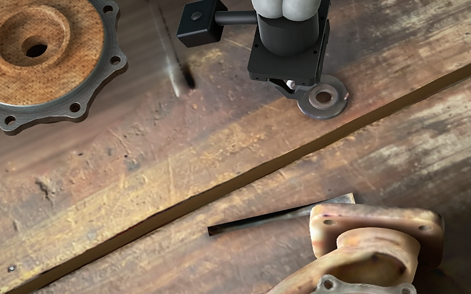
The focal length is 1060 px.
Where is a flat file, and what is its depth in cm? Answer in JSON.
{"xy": [211, 230], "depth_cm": 105.6}
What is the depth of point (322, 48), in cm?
103.1
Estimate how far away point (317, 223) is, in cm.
94.4
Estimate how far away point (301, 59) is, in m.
1.002
